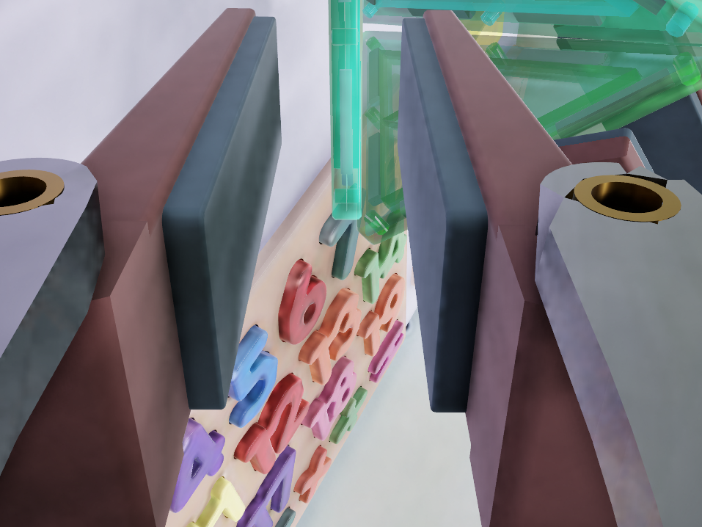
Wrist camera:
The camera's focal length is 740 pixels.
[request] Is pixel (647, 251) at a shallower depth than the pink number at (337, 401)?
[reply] yes
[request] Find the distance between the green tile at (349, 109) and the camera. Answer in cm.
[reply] I'd say 14.4 cm.
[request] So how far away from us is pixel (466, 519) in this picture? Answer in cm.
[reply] Its depth is about 45.8 cm.
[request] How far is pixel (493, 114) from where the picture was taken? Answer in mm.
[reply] The camera is 68 mm from pixel (493, 114).
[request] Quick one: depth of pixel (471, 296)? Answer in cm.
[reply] About 5.7 cm.
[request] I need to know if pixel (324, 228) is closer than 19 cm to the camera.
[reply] no
